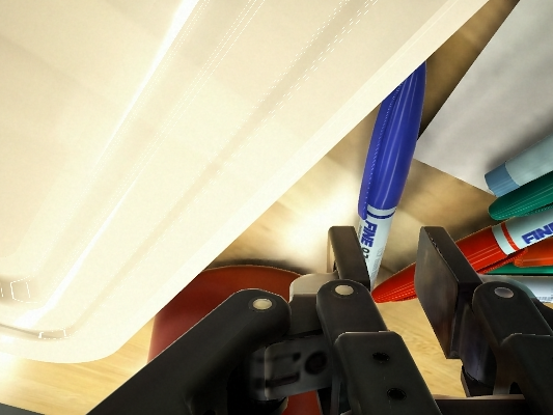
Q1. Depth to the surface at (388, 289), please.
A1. About 0.21 meters.

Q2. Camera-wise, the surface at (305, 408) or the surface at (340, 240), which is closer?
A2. The surface at (340, 240).

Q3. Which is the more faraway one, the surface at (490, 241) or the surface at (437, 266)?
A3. The surface at (490, 241).

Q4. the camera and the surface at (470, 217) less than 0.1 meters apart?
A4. No.

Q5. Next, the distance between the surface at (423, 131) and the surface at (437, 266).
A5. About 0.04 meters.

